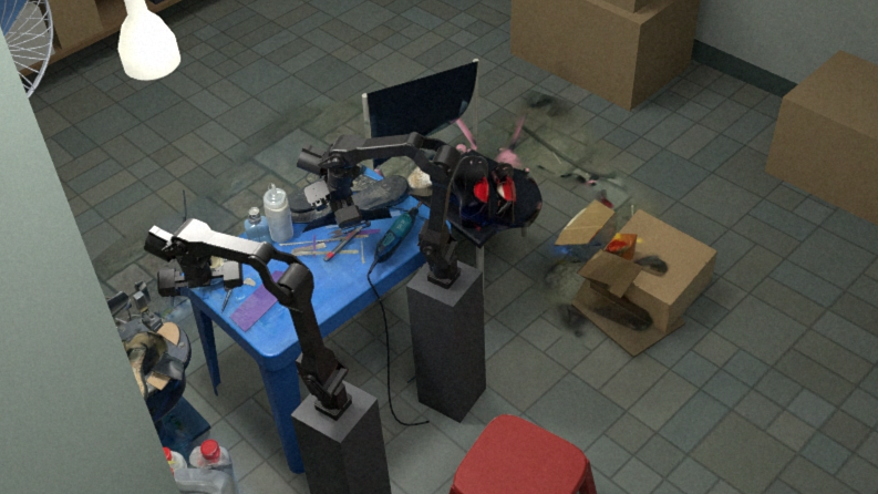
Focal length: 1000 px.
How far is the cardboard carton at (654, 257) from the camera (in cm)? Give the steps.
Physical size ≈ 30.5 cm
Edge pixels: (624, 308), (673, 227)
Apparent size = √((673 − 624)² + (308 − 227)²) = 95 px
Distance = focal length × physical size / apparent size = 1000 × 30.5 / 95 = 321.1 cm
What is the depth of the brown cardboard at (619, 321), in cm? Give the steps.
Physical size ≈ 28.2 cm
Edge pixels: (572, 303), (661, 338)
Apparent size = √((661 − 572)² + (338 − 303)²) = 96 px
Distance = focal length × physical size / apparent size = 1000 × 28.2 / 96 = 293.8 cm
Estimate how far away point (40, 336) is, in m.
1.054
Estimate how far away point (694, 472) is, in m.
2.597
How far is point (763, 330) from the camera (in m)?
2.925
